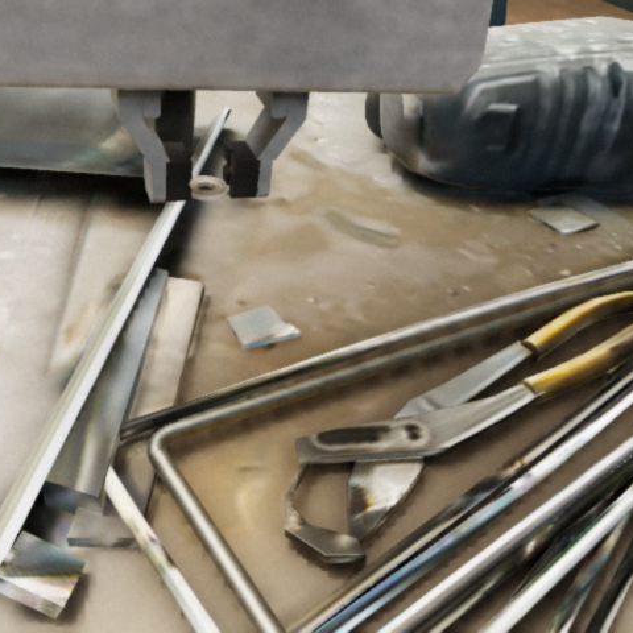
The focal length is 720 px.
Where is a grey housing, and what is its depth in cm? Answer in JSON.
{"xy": [605, 69], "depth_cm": 41.1}
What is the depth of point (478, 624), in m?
0.235
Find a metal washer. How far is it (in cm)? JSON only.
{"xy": [197, 182], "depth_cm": 28.4}
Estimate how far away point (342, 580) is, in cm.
24.2
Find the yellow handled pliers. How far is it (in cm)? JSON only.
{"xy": [397, 463], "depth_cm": 27.4}
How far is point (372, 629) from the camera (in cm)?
23.0
